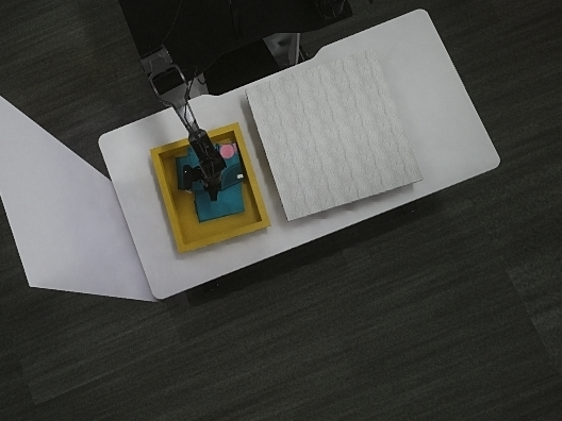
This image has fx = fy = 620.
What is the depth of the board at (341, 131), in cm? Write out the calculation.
True span ≈ 43.0 cm
Edge pixels: (266, 156), (398, 113)
Span in pixels = √((398 - 266)² + (156 - 113)²) = 139 px
Distance from the camera = focal length · true span / span in pixels = 620 · 43.0 / 139 = 191.8 cm
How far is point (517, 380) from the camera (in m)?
2.57
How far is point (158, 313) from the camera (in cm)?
274.2
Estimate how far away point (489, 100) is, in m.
2.79
